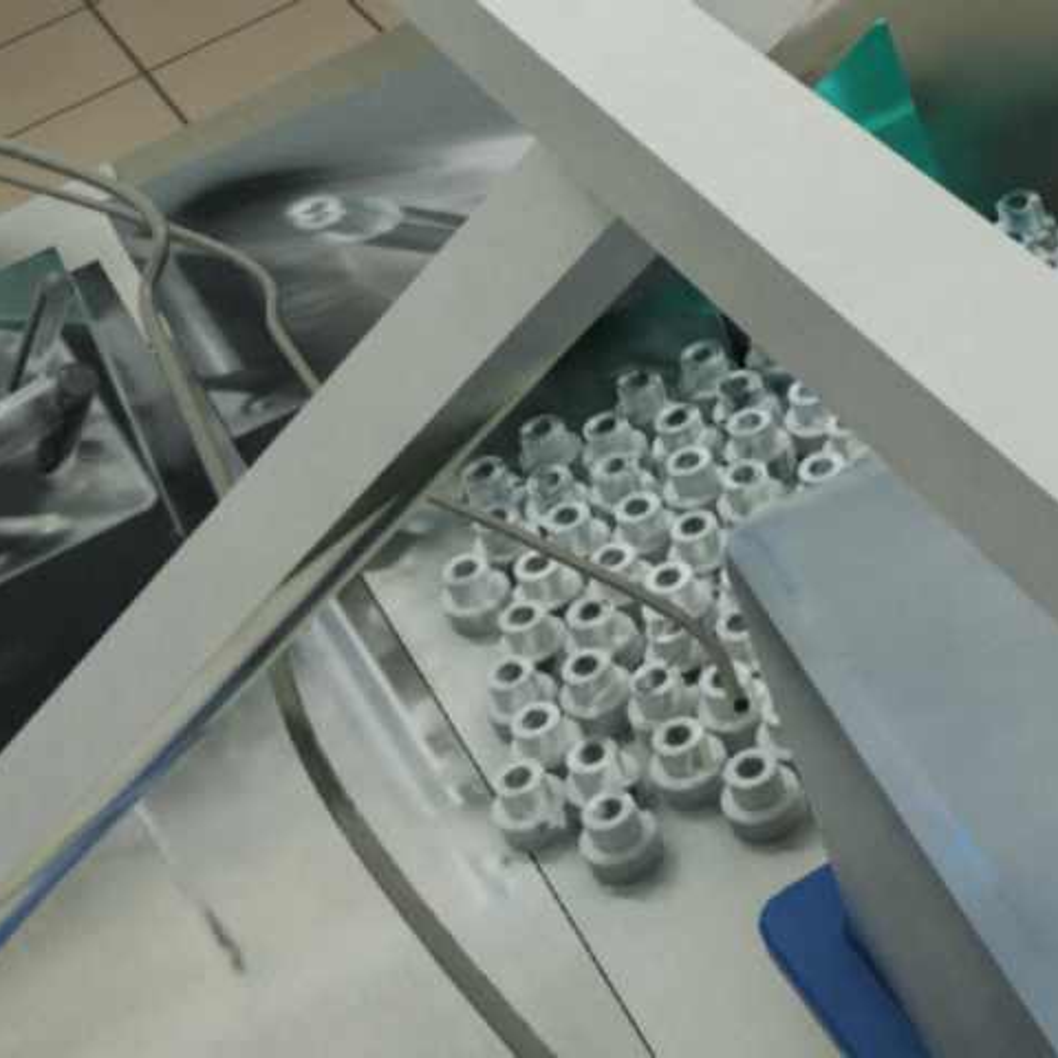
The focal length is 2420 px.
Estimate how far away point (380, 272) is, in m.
1.074
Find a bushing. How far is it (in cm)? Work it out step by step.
Position in the image: (543, 814)
Opposite edges: (514, 760), (544, 849)
Apparent span = √((544 - 514)² + (849 - 760)²) = 94 px
True span ≈ 3.5 cm
Distance = focal length × true span / apparent span = 2420 × 3.5 / 94 = 90.1 cm
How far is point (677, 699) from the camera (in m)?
0.914
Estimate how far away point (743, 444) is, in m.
1.018
